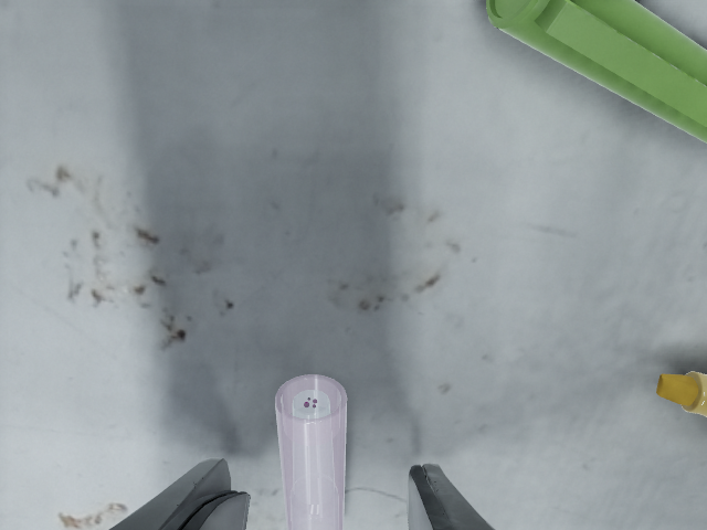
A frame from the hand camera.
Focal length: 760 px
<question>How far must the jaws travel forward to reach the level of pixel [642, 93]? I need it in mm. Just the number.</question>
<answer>14</answer>
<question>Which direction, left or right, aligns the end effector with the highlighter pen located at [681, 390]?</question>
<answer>right</answer>
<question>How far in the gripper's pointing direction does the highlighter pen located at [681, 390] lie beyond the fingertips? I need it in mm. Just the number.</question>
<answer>5</answer>
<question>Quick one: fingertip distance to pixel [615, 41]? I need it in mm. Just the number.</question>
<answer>86</answer>
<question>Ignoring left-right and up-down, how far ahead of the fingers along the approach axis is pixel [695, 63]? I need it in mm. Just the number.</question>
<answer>15</answer>
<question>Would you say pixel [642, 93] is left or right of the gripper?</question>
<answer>right</answer>
